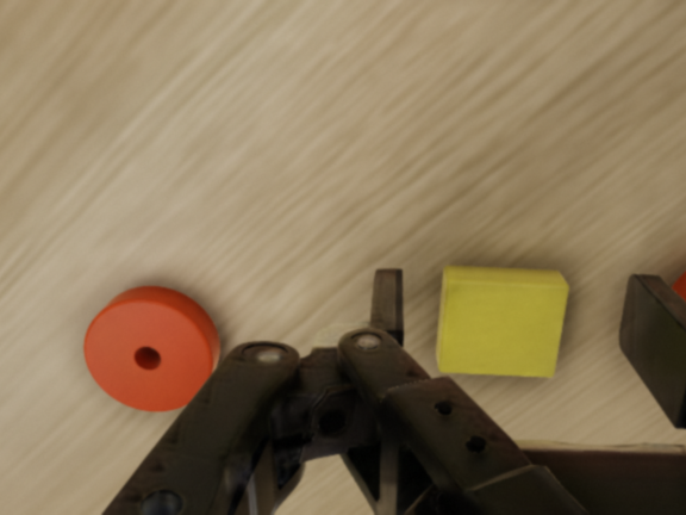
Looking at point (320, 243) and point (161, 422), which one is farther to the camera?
point (161, 422)

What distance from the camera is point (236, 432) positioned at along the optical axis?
95mm

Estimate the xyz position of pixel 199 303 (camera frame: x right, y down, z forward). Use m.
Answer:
(-0.041, 0.013, 0.182)

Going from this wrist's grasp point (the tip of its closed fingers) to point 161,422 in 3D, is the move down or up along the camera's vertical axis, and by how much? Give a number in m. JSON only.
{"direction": "down", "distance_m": 0.040}

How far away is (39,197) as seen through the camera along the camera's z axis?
0.173 meters

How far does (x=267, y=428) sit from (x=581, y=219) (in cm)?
10.6

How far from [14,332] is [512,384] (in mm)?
148

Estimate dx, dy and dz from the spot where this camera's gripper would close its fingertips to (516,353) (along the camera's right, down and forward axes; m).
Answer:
(0.003, 0.015, 0.002)

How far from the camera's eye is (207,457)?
0.090 metres

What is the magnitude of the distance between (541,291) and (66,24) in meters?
0.137

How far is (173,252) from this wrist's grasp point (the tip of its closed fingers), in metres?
0.093

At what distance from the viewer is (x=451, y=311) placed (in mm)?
166

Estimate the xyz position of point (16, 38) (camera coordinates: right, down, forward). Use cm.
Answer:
(-8.0, -5.4, 15.8)

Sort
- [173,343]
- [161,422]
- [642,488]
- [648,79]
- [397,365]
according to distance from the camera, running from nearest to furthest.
[642,488] < [397,365] < [648,79] < [173,343] < [161,422]

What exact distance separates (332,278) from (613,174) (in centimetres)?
8.0

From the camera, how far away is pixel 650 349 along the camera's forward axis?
14.4 cm

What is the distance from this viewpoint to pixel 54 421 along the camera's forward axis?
0.655 feet

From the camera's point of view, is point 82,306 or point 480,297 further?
point 82,306

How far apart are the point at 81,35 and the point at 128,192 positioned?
40 millimetres

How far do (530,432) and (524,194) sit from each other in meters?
0.076

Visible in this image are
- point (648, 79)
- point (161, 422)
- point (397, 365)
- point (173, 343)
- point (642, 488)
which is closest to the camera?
point (642, 488)

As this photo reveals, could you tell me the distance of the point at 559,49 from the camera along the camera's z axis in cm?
15.2

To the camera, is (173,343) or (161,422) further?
(161,422)

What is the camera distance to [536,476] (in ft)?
0.254

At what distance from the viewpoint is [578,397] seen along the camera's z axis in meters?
0.187

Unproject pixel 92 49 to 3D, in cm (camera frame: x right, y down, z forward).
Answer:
(-6.2, -5.1, 15.8)

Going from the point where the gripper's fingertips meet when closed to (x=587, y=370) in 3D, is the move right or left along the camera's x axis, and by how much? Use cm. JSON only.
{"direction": "right", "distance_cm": 2.8}
